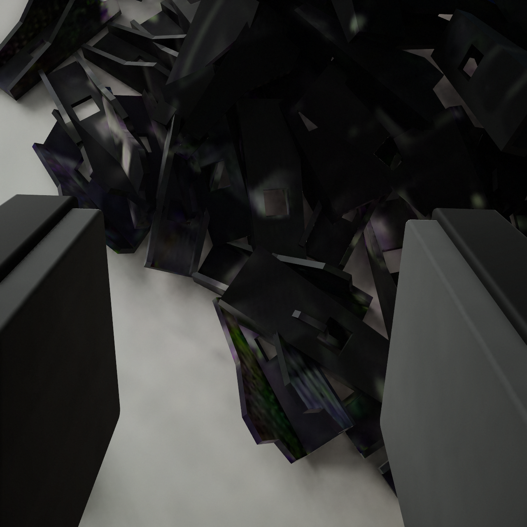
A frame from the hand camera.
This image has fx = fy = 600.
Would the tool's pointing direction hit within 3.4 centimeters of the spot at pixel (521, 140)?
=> nope
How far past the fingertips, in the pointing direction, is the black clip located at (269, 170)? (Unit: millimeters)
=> About 97 millimeters along the axis.
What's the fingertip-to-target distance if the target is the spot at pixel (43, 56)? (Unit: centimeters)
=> It's 15.3 centimeters.
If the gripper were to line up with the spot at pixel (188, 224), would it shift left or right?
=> Easy: left.
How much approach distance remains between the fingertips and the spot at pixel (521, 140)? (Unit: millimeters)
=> 83 millimeters forward.
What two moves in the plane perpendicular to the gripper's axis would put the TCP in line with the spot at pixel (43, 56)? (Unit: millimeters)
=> The in-plane displacement from the gripper axis to the spot at pixel (43, 56) amounts to 70 millimeters left and 17 millimeters up.
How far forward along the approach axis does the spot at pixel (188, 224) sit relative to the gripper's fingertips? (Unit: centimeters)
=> About 10.2 centimeters.
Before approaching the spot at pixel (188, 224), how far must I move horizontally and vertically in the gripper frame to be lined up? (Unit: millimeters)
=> It's 22 millimeters left and 26 millimeters down in the gripper's frame.
